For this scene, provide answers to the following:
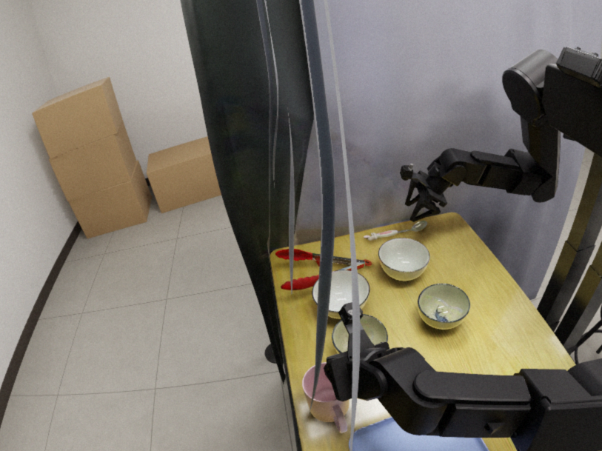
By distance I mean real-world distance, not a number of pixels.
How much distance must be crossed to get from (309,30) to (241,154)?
660mm

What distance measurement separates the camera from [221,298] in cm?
192.4

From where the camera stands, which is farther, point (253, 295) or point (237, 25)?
point (253, 295)

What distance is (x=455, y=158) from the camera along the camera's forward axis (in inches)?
31.12

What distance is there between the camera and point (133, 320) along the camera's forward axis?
184.9 cm

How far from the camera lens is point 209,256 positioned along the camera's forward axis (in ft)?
7.35

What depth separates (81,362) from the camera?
161.6cm

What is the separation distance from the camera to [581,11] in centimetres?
75.7

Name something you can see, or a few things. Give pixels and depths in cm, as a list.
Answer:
- white bowl [395,261]: 90.4 cm
- fish pattern bowl [441,300]: 76.7 cm

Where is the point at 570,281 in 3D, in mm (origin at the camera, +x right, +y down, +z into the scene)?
(682, 138, 730)

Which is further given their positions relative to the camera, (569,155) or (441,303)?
(569,155)

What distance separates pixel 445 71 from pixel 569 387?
76.8cm

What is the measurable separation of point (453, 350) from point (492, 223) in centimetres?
64.9

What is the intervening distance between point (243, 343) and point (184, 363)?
0.997 ft

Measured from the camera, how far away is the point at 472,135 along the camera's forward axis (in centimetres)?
93.5

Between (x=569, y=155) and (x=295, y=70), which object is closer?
(x=295, y=70)

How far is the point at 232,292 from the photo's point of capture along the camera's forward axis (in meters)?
1.95

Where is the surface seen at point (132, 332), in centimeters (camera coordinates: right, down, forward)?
(-92.7, 58.2, 177.7)
